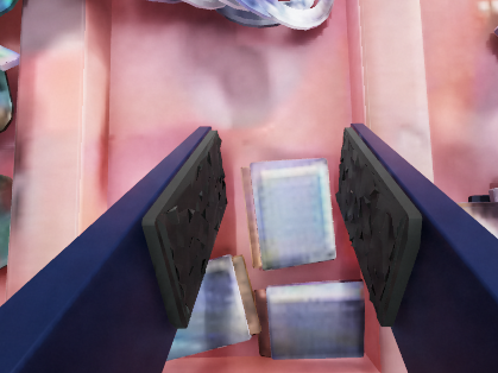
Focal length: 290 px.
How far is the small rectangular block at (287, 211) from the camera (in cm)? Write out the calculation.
Real size: about 3.7 cm
Opposite edges: (283, 160), (293, 266)
Size in pixels = sqrt((293 - 283)^2 + (266 - 160)^2) = 106 px
Depth = focal length * real size / size in pixels = 290 * 3.7 / 106 = 10.1 cm
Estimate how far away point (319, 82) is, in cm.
10.8
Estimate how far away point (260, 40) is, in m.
0.110
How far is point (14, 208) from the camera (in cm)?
9.1
